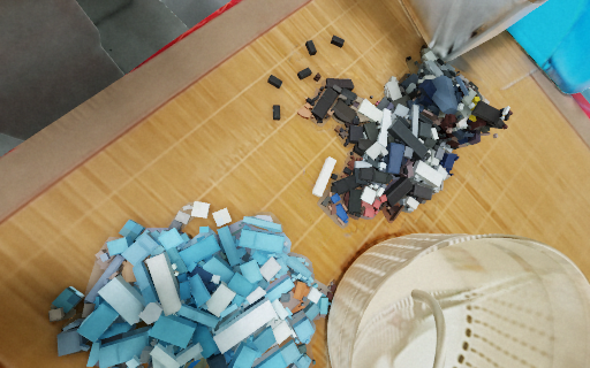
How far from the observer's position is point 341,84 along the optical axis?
29.0cm

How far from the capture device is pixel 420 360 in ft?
0.909

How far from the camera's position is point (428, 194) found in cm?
29.4

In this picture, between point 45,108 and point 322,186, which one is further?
point 45,108

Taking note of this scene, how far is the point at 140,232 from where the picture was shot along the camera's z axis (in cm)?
22.1

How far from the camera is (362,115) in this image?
29.4 cm

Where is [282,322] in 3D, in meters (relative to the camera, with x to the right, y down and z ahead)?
(-0.013, 0.145, 0.238)

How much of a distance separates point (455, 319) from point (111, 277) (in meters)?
0.394

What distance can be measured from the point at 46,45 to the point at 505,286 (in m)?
0.574

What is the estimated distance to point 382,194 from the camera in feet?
0.931

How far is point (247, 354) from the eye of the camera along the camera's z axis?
21.9cm

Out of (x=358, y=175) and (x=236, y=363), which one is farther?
(x=358, y=175)

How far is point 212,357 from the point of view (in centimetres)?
21.1

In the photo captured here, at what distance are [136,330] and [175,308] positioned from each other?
5.2 centimetres

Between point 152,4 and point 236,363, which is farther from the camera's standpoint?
point 152,4

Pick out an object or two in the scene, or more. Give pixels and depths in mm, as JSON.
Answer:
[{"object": "long white brick", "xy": [327, 163], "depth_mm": 274}, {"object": "blue brick", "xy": [178, 334], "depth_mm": 199}]

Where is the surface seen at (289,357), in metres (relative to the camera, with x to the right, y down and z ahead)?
(-0.005, 0.180, 0.237)
